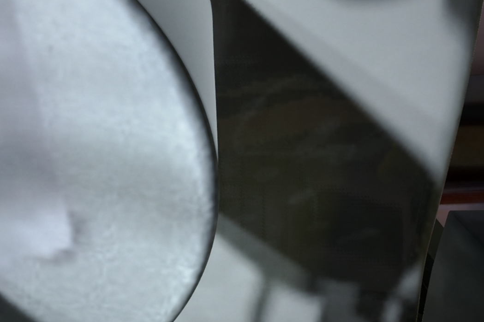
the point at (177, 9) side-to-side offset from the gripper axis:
0.004 meters to the right
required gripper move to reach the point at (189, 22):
0.006 meters to the right / 0.030 meters up / 0.017 meters forward
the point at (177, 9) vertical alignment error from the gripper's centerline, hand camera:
0.033 meters up
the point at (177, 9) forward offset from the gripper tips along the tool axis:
0.013 meters
